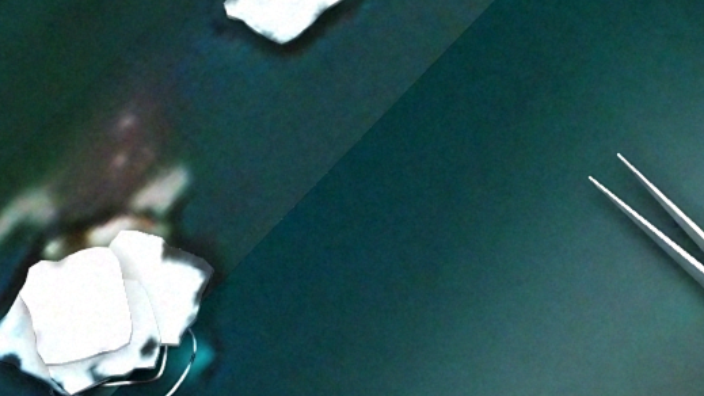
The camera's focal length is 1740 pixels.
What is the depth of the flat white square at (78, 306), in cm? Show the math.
Physical span ~ 3.2 cm
Edges: (31, 319), (126, 293)
Span in the image = sqrt((126 - 31)**2 + (319 - 293)**2) = 98 px
Distance from the camera = focal length * physical span / span in the image = 1740 * 3.2 / 98 = 56.8 cm
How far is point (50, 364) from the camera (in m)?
0.560
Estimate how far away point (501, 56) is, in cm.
62.0
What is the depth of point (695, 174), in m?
0.590
